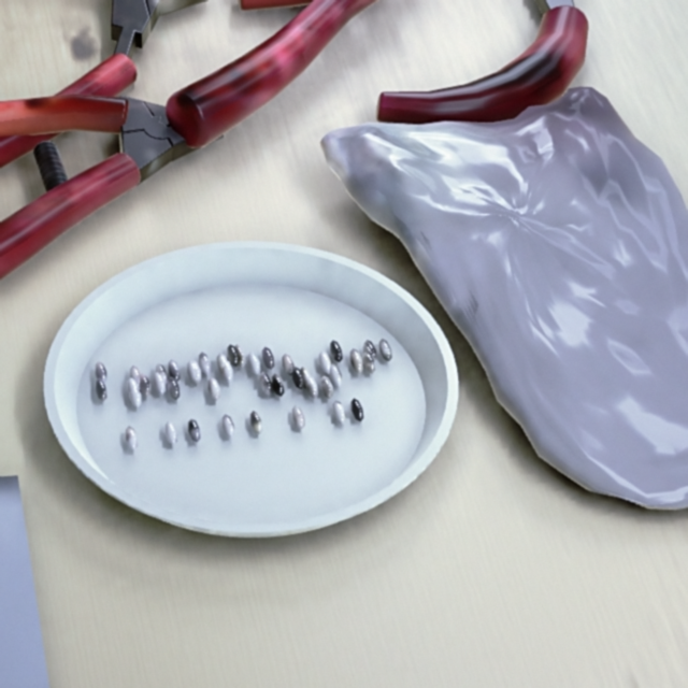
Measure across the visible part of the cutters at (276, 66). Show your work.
Actual size ≈ 1.6 cm
Endpoints: (261, 43), (288, 84)
Size in the image = √((288 - 261)² + (84 - 43)²) = 49 px
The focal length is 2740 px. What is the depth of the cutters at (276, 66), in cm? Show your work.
Distance from the camera = focal length · actual size / size in the image = 2740 · 1.6 / 49 = 89.5 cm
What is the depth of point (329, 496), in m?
0.773
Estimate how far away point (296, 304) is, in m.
0.830
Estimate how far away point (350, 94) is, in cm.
90.8
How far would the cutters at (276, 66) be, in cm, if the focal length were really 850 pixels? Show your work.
Distance from the camera = focal length · actual size / size in the image = 850 · 1.6 / 49 = 27.8 cm
